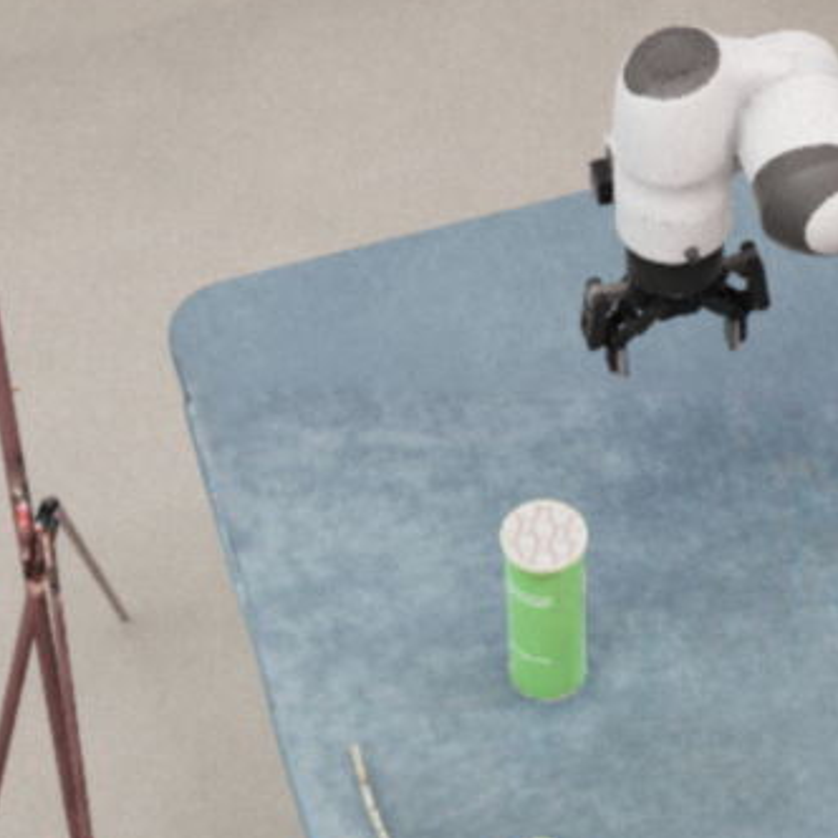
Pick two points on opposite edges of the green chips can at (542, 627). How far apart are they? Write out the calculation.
Actual size ≈ 6.2 cm
Edges: (510, 629), (585, 626)
Apparent size = √((585 − 510)² + (629 − 626)²) = 75 px
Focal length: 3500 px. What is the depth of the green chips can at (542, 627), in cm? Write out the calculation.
Depth = focal length × actual size ÷ apparent size = 3500 × 6.2 ÷ 75 = 289.3 cm
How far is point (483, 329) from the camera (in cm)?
319.0
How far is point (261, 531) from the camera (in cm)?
306.0
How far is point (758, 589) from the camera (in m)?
3.010
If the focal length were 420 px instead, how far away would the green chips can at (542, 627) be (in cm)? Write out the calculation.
Depth = focal length × actual size ÷ apparent size = 420 × 6.2 ÷ 75 = 34.7 cm
